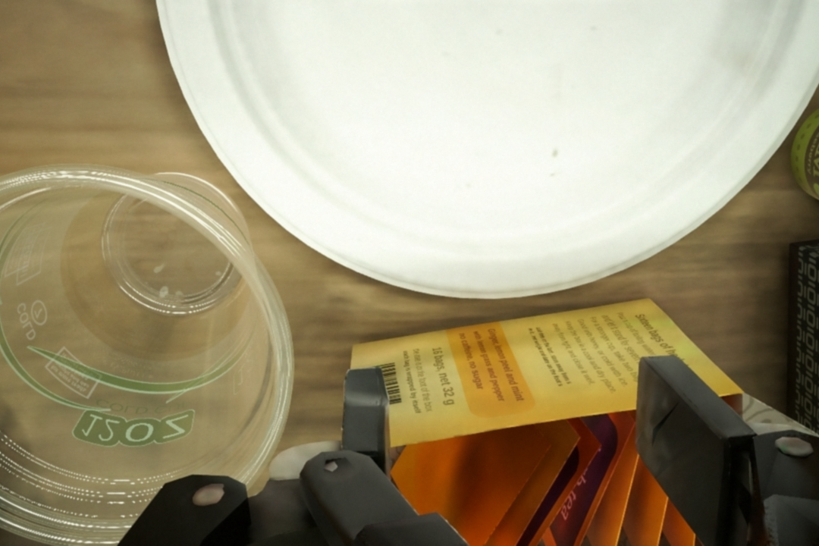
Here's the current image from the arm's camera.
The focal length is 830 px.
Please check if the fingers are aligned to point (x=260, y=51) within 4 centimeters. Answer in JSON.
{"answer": false}
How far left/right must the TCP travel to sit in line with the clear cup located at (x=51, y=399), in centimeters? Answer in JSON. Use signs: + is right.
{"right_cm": -11.8}
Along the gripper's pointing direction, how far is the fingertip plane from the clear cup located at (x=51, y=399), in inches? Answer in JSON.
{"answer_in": 2.6}
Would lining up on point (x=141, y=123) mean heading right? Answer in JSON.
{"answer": false}
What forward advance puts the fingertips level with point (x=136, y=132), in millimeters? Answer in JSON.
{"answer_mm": 140}
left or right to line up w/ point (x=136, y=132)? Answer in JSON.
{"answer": "left"}
